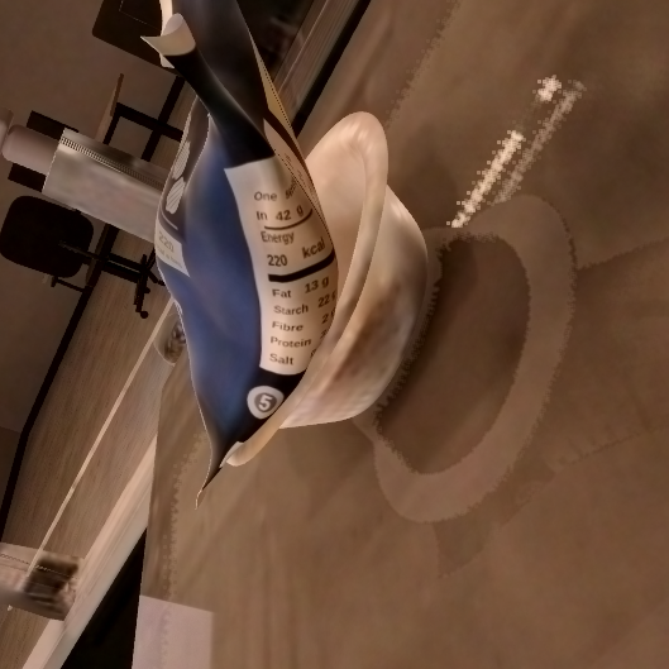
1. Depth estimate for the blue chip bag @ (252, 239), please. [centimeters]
27.2
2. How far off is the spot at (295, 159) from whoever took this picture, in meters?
0.297
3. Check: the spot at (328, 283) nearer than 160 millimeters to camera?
no
